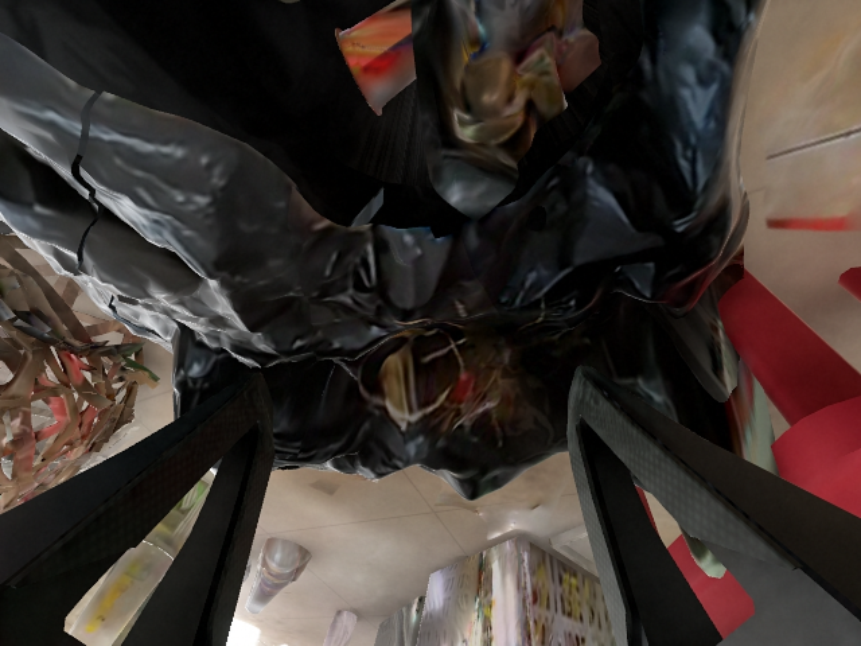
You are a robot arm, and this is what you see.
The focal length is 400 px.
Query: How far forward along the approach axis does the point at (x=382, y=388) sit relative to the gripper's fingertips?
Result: About 15.8 cm
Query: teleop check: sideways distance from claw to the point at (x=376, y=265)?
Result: Left 2.7 cm
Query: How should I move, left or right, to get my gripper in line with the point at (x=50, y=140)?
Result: Left
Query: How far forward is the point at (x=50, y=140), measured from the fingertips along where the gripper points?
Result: About 9.2 cm
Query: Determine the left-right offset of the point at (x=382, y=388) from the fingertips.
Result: Left 3.2 cm
